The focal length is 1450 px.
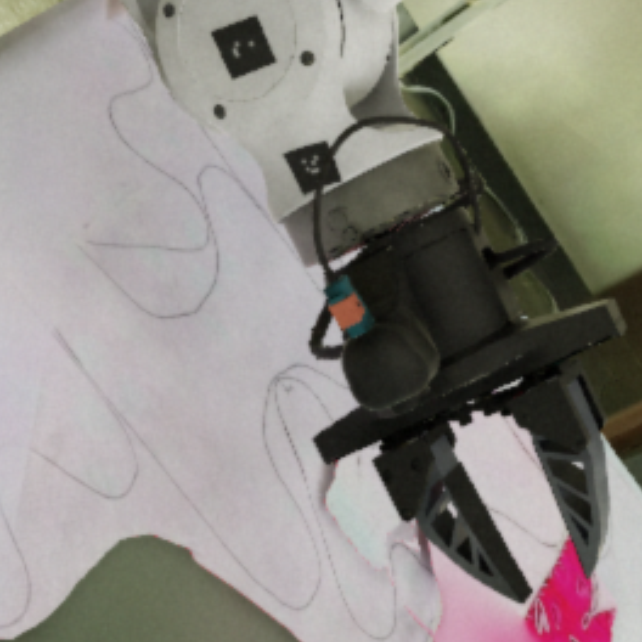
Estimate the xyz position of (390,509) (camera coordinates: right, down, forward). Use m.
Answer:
(0.041, 0.112, 0.856)

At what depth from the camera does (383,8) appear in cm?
61.9

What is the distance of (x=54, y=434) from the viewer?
2.160 feet

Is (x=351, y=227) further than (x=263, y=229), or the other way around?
(x=263, y=229)

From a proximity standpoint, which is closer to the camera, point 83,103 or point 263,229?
point 83,103

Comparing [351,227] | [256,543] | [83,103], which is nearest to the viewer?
[351,227]

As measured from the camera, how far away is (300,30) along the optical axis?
58.5cm

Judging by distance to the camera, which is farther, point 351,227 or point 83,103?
point 83,103

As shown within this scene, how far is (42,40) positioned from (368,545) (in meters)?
0.329

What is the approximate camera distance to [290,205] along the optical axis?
2.014 ft

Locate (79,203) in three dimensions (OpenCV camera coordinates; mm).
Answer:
(-124, -60, 759)

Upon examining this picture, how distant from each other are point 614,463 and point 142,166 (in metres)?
0.536

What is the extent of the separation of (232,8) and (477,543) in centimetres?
24.9

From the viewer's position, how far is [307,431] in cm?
82.8

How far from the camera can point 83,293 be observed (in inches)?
28.54

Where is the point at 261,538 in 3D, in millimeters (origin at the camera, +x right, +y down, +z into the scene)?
(-31, 113, 746)

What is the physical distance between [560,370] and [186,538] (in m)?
0.205

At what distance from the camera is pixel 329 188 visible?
603mm

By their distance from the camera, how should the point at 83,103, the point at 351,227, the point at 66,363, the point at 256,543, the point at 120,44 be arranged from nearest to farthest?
the point at 351,227, the point at 66,363, the point at 256,543, the point at 83,103, the point at 120,44

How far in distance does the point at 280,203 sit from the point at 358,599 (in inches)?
10.68

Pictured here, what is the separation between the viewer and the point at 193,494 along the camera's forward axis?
2.362 feet

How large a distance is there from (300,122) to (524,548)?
46.2cm

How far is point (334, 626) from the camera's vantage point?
2.503 ft
